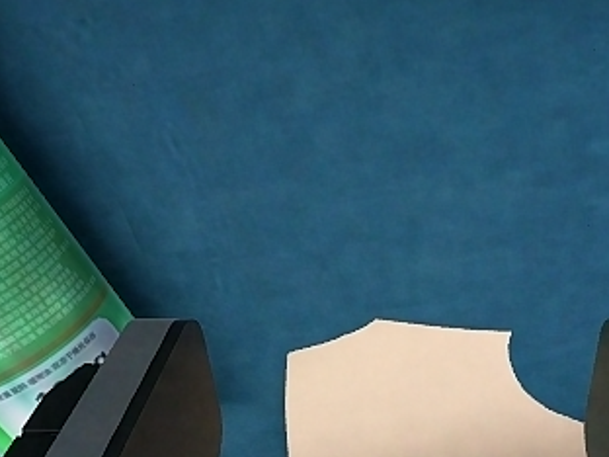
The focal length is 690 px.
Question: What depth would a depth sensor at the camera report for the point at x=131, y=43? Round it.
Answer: Around 24 centimeters.

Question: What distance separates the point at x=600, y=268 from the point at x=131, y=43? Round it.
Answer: The distance is about 18 centimeters.

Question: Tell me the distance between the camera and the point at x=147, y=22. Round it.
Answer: Roughly 24 centimeters.

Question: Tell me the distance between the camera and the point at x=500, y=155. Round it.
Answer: 24 centimeters from the camera.

